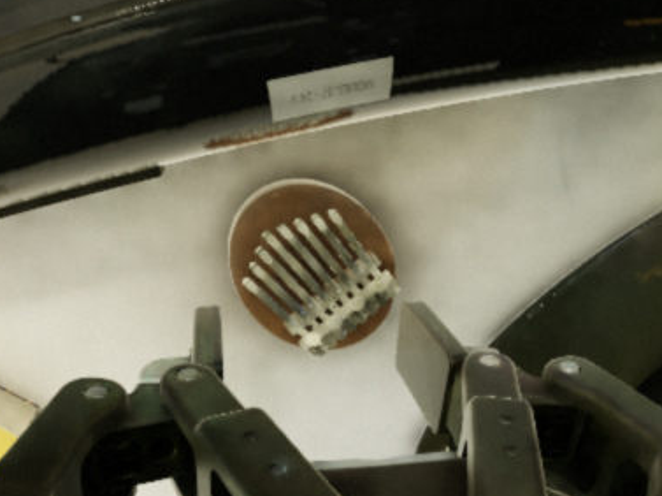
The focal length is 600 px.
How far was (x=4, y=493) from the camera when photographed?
0.074 meters

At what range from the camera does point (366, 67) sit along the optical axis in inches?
5.18

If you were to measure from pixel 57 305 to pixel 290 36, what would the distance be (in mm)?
148

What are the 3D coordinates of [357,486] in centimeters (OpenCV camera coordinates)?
(0.5, 3.8, 9.0)

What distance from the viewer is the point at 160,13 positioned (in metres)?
0.112

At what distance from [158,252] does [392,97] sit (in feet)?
0.361

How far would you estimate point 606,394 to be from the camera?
115 millimetres

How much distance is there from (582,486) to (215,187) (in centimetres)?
15.2

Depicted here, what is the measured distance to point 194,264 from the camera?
0.708 ft

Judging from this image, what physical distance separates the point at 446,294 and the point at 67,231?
0.149 metres

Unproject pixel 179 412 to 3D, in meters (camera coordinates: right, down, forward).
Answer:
(-0.027, 0.030, 0.103)

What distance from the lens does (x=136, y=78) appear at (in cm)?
11.8

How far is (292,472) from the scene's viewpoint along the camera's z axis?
0.082m

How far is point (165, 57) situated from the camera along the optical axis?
0.383 ft

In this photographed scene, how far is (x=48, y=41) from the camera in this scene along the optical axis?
0.109 meters

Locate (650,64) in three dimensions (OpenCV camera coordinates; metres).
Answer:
(0.099, -0.055, 0.159)

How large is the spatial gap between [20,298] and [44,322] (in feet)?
0.046
